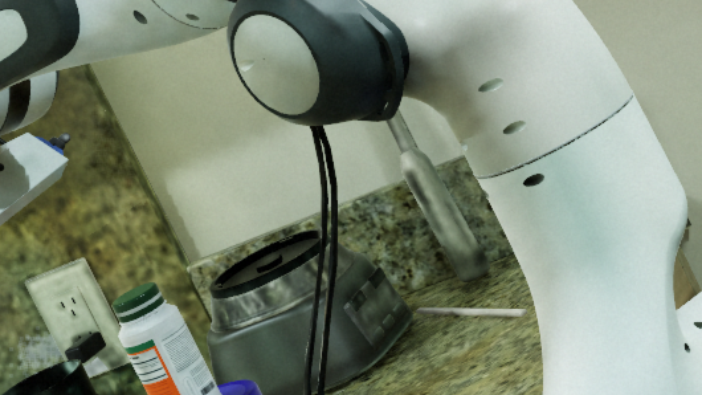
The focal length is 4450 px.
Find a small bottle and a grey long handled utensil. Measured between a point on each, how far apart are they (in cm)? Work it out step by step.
Small bottle: pixel (190, 394), depth ~ 337.8 cm
Grey long handled utensil: pixel (462, 253), depth ~ 412.7 cm
Difference in the image plane ~ 29.6 cm
Depth difference = 412.7 - 337.8 = 74.9 cm
Distance = sqrt(difference in the image plane**2 + depth difference**2) = sqrt(29.6**2 + 74.9**2) = 80.5 cm
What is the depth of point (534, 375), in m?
3.738
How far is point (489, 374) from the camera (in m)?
3.810
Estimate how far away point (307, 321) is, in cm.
399.7
